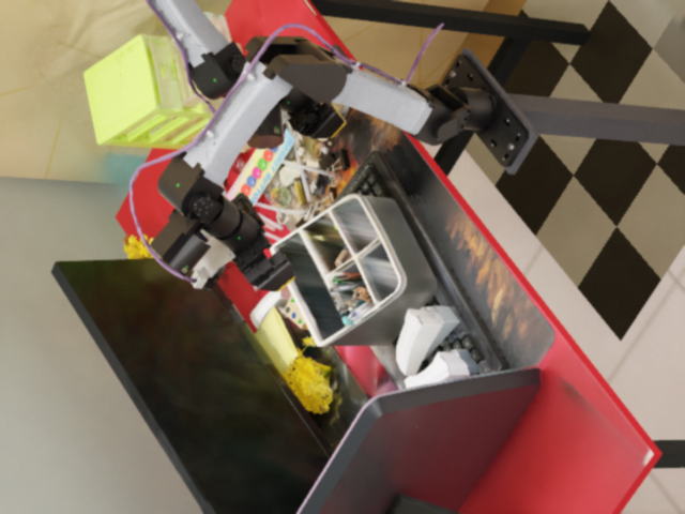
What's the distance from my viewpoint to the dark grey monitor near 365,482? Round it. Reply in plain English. Seen from the camera, the dark grey monitor near 365,482 lies at a depth of 395 cm.
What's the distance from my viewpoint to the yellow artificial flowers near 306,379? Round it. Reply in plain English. Seen from the camera, the yellow artificial flowers near 306,379 lies at a depth of 449 cm.
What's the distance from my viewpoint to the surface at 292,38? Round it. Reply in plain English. Seen from the camera, the surface at 292,38 lies at a depth of 401 cm.
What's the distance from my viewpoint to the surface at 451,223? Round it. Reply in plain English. Seen from the camera, the surface at 451,223 lies at a depth of 432 cm.
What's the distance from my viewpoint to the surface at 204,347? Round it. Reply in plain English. Seen from the camera, the surface at 204,347 lies at a depth of 445 cm.
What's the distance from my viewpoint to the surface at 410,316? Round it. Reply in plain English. Seen from the camera, the surface at 410,316 lies at a depth of 424 cm.
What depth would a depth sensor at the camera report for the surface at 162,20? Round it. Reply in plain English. The depth of the surface at 162,20 is 425 cm.
